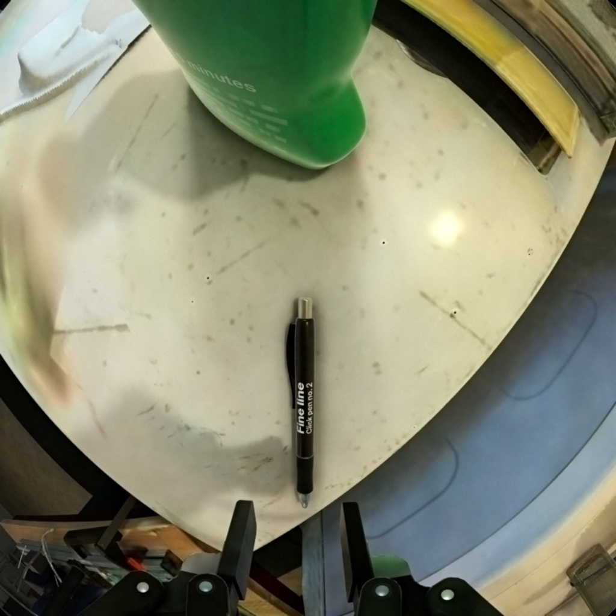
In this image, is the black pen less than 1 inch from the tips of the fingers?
nope
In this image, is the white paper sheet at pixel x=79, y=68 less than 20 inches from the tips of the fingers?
yep
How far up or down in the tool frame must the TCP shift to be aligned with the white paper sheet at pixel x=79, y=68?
up by 10.5 inches
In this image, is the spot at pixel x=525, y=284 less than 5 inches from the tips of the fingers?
nope
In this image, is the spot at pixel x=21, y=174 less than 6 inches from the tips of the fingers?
nope
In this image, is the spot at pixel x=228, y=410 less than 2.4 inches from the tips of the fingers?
nope
